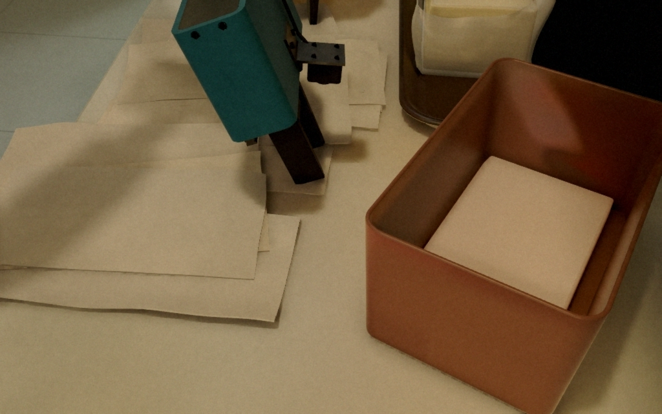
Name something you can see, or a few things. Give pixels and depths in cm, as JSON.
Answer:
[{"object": "reddish-brown box", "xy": [625, 134], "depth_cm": 47.1}, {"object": "white paper towel", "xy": [205, 300], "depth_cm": 43.7}]

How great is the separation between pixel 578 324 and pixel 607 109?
208mm

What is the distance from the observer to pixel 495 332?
1.156 ft

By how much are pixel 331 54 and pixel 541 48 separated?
0.997 feet

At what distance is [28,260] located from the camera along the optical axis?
46.0 centimetres

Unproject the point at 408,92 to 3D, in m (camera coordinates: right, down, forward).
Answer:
(0.068, -0.101, 0.595)

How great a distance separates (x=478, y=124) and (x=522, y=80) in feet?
0.145

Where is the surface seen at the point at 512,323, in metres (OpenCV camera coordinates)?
(0.091, 0.058, 0.340)

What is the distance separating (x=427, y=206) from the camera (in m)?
0.451

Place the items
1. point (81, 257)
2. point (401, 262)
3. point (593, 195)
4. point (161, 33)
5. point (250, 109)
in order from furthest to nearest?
point (161, 33)
point (593, 195)
point (81, 257)
point (250, 109)
point (401, 262)

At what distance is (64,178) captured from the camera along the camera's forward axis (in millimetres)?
522

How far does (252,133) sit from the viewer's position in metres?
0.433

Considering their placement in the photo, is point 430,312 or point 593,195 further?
point 593,195

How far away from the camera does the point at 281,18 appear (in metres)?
0.463

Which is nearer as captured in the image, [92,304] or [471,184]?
[92,304]

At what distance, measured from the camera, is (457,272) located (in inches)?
13.33

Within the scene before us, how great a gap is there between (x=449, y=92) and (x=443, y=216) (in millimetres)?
170

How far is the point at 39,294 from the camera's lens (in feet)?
1.442
